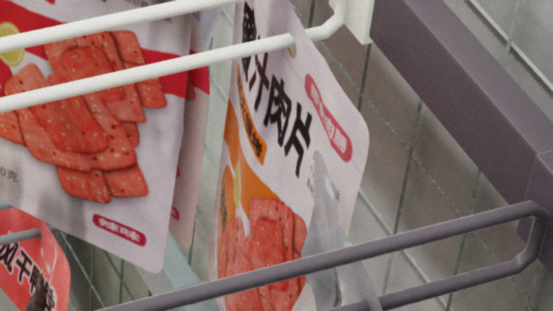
Give me the direct distance from point <32, 64> to point <98, 134>.
(A) 9 cm
(B) 5 cm
(B) 5 cm

Between point <32, 64> and point <278, 41>, which is nearer the lens?
(A) point <278, 41>
(B) point <32, 64>
(A) point <278, 41>

How far from point <278, 41> is point <284, 73>, in cm? A rough figure will do.
2 cm

Which sits closer to the camera, point <60, 156> or point <284, 73>, in this frame?
(A) point <60, 156>
(B) point <284, 73>
(B) point <284, 73>

Tell me the distance from the viewpoint to point <42, 165>.
(A) 85 cm
(B) 180 cm
(A) 85 cm

